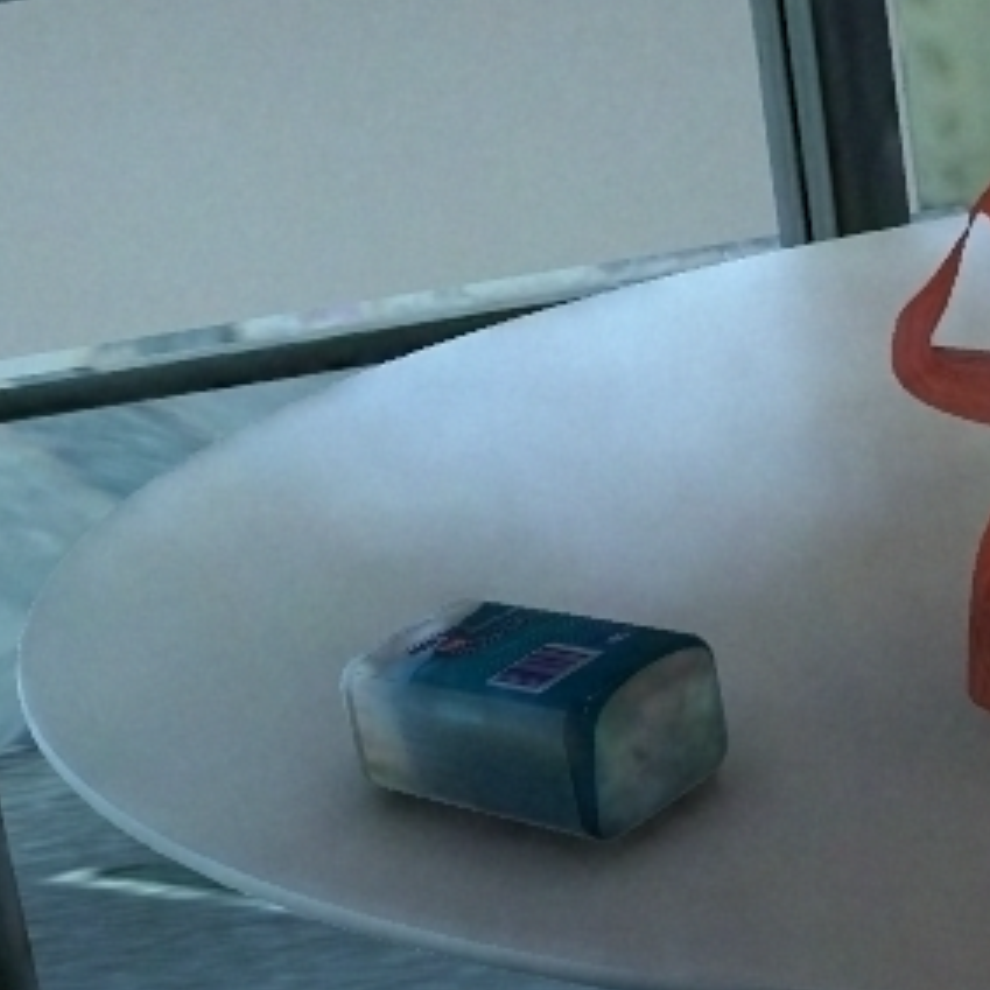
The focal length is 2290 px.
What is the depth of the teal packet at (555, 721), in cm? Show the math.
Physical span: about 10.6 cm
Edge pixels: (343, 686), (727, 750)
Apparent span = sqrt((727 - 343)^2 + (750 - 686)^2) = 389 px
Distance = focal length * physical span / apparent span = 2290 * 10.6 / 389 = 62.4 cm
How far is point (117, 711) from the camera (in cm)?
74.8
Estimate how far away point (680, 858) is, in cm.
56.9
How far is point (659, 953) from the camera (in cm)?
52.3
